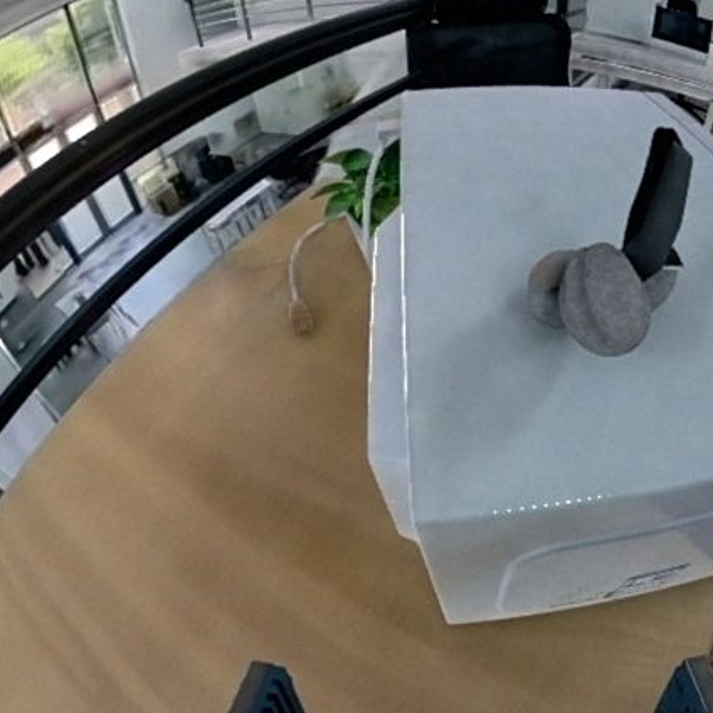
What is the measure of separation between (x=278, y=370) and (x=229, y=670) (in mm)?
346

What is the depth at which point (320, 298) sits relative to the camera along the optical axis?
2.166 feet

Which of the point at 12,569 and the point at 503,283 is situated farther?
the point at 12,569

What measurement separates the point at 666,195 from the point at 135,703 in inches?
22.08

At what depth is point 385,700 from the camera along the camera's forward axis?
32.5 centimetres

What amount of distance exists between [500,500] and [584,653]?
0.926 ft

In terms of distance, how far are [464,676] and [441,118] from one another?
0.49 meters

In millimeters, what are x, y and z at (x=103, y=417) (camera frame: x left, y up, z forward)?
(354, -78, 597)

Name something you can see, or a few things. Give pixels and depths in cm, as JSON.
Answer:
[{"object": "potted plant", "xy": [348, 204], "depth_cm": 58.1}]

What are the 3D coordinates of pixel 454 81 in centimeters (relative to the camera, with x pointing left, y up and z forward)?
(-23.5, 76.7, 115.3)

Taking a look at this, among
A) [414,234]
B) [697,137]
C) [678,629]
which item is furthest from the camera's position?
[697,137]

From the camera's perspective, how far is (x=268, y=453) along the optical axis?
51.1 cm

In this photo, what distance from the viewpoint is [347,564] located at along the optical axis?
41.3cm

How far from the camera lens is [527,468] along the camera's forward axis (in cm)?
16.4

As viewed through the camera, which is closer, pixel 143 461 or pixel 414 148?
pixel 414 148

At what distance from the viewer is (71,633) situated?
406 millimetres

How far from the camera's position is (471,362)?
20.2 cm

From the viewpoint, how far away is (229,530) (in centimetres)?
45.8
